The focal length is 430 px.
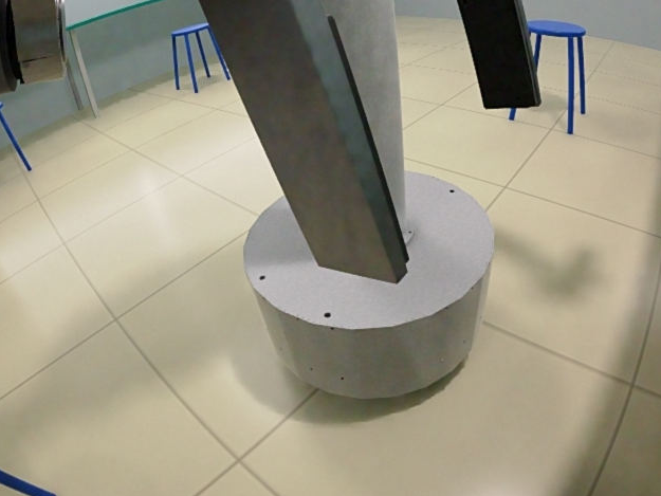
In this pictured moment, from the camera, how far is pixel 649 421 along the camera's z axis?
0.672m

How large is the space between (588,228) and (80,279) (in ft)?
5.491

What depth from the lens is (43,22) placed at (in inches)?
6.86

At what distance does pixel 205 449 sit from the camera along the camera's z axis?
0.805 meters

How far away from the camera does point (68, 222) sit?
1605mm

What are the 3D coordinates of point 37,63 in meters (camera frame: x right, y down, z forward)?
(-0.170, -0.100, 0.188)

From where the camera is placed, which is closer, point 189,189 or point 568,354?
point 568,354

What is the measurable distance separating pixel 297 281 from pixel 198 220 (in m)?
0.853

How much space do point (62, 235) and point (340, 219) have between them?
5.982ft

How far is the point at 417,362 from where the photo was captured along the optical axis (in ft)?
2.416

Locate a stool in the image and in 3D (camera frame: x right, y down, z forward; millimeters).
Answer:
(34, 491), at (-598, 521, 632)

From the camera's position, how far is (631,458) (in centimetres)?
62.7

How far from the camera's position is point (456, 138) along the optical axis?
1751 mm

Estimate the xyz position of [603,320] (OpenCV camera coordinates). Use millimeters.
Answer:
(672, 200, 901)

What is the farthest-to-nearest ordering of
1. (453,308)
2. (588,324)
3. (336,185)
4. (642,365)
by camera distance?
1. (588,324)
2. (642,365)
3. (453,308)
4. (336,185)

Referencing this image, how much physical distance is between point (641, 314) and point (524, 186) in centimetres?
65.9

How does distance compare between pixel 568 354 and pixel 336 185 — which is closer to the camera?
pixel 336 185

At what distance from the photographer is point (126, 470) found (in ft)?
2.511
